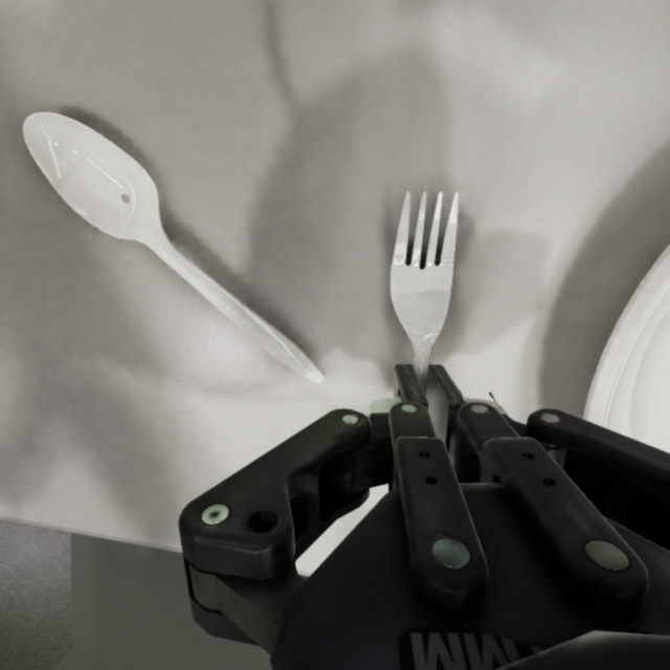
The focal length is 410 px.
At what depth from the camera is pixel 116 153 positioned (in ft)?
0.484

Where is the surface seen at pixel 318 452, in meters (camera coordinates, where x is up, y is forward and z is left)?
(-0.030, 0.103, 0.004)

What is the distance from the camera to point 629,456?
99 millimetres

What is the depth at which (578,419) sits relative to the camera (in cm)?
11.6

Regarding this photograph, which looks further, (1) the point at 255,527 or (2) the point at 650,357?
(2) the point at 650,357

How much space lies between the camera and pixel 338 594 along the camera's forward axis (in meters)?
0.068

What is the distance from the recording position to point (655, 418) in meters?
0.177

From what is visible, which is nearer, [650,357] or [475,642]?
[475,642]

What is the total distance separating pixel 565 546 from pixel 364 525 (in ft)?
0.118

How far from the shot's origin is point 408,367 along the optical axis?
16.0cm

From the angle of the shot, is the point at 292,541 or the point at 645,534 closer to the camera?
the point at 292,541

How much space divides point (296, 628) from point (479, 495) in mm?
48

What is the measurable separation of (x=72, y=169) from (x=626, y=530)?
0.198m

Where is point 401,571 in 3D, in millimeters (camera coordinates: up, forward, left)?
(-41, 72, -12)

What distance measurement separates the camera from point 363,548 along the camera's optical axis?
7.7 cm

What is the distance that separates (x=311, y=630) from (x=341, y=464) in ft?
0.184

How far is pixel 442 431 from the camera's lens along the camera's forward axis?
0.140 metres
